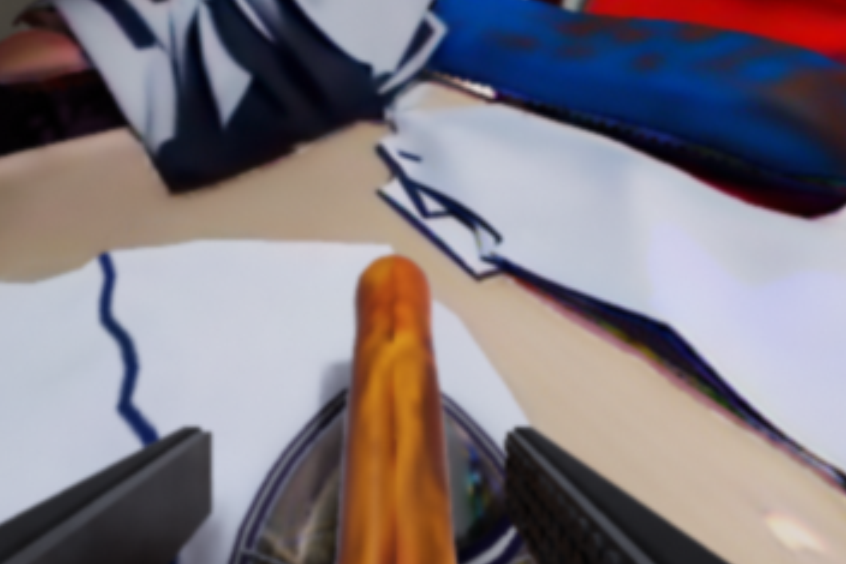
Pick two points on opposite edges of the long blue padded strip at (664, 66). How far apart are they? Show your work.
Physical size ~ 12.0 cm
Edges: (644, 135), (678, 21)
Size in pixels = sqrt((678 - 644)**2 + (135 - 21)**2) = 119 px
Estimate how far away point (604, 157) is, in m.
0.417
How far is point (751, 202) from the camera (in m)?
0.382
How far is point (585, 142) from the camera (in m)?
0.444
